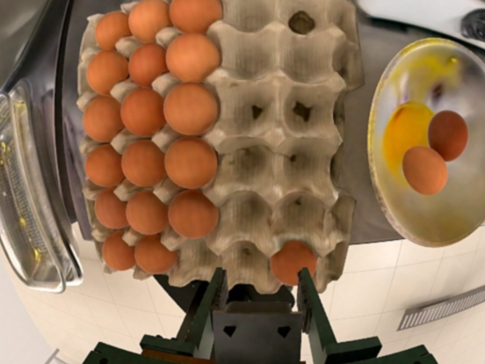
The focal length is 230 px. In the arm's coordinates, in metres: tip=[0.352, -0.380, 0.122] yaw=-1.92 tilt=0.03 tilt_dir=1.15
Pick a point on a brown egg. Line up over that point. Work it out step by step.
Brown egg: at (194, 218)
Where the gripper would land: (264, 254)
Gap right in the image ~ -0.057 m
Gap up in the image ~ 0.037 m
Image right, in the arm's axes = (cos(yaw), sin(yaw)) = (cos(-1.92), sin(-1.92)) = (-0.342, -0.940)
Image up, in the arm's axes = (-sin(yaw), cos(yaw)) = (0.940, -0.342)
Move = gap right * image right + gap up * image up = -0.057 * (-0.342, -0.940) + 0.037 * (0.940, -0.342) = (0.054, 0.041) m
Target = tip + move = (0.352, -0.380) + (0.054, 0.041) = (0.406, -0.339) m
Distance to move = sqrt(0.054**2 + 0.041**2) = 0.068 m
Lined up already (within 0.02 m)? 0.068 >= 0.02, so no
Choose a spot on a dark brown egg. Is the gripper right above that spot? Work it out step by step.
Dark brown egg: at (455, 134)
Where the gripper would land: (264, 254)
Gap right in the image ~ 0.184 m
Gap up in the image ~ 0.116 m
Image right, in the arm's axes = (cos(yaw), sin(yaw)) = (cos(-1.92), sin(-1.92)) = (-0.342, -0.940)
Image up, in the arm's axes = (-sin(yaw), cos(yaw)) = (0.940, -0.342)
Move = gap right * image right + gap up * image up = 0.184 * (-0.342, -0.940) + 0.116 * (0.940, -0.342) = (0.046, -0.213) m
Target = tip + move = (0.352, -0.380) + (0.046, -0.213) = (0.398, -0.593) m
Distance to move = sqrt(0.046**2 + (-0.213)**2) = 0.218 m
Lined up (within 0.02 m)? 0.218 >= 0.02, so no
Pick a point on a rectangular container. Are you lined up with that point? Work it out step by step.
Rectangular container: at (12, 154)
Where the gripper would land: (264, 254)
Gap right in the image ~ -0.430 m
Gap up in the image ~ 0.111 m
Image right, in the arm's axes = (cos(yaw), sin(yaw)) = (cos(-1.92), sin(-1.92)) = (-0.342, -0.940)
Image up, in the arm's axes = (-sin(yaw), cos(yaw)) = (0.940, -0.342)
Move = gap right * image right + gap up * image up = -0.430 * (-0.342, -0.940) + 0.111 * (0.940, -0.342) = (0.251, 0.366) m
Target = tip + move = (0.352, -0.380) + (0.251, 0.366) = (0.603, -0.014) m
Distance to move = sqrt(0.251**2 + 0.366**2) = 0.444 m
Lined up (within 0.02 m)? 0.444 >= 0.02, so no
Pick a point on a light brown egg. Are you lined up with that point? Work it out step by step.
Light brown egg: at (423, 177)
Where the gripper would land: (264, 254)
Gap right in the image ~ 0.148 m
Gap up in the image ~ 0.072 m
Image right, in the arm's axes = (cos(yaw), sin(yaw)) = (cos(-1.92), sin(-1.92)) = (-0.342, -0.940)
Image up, in the arm's axes = (-sin(yaw), cos(yaw)) = (0.940, -0.342)
Move = gap right * image right + gap up * image up = 0.148 * (-0.342, -0.940) + 0.072 * (0.940, -0.342) = (0.017, -0.164) m
Target = tip + move = (0.352, -0.380) + (0.017, -0.164) = (0.369, -0.544) m
Distance to move = sqrt(0.017**2 + (-0.164)**2) = 0.165 m
Lined up (within 0.02 m)? 0.165 >= 0.02, so no
